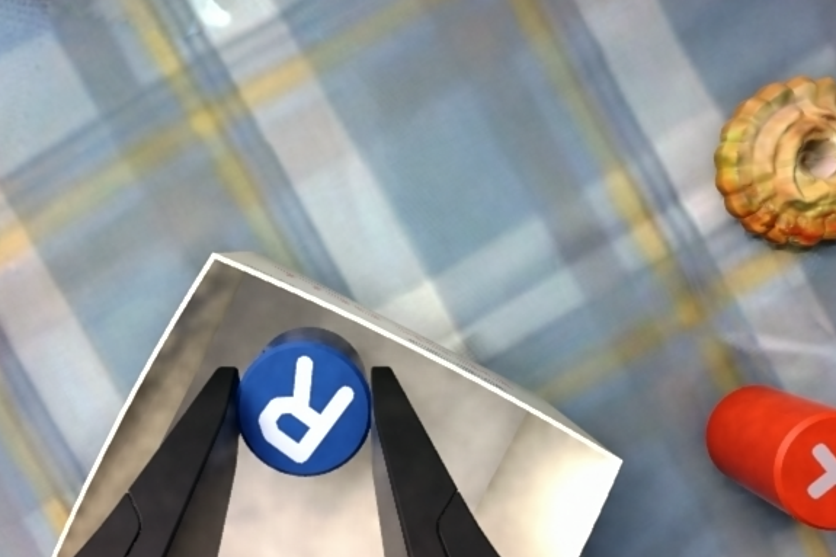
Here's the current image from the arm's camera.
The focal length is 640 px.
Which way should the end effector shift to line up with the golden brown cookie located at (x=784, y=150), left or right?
I'd say right.

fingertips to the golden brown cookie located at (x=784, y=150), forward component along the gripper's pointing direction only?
5.7 centimetres forward.

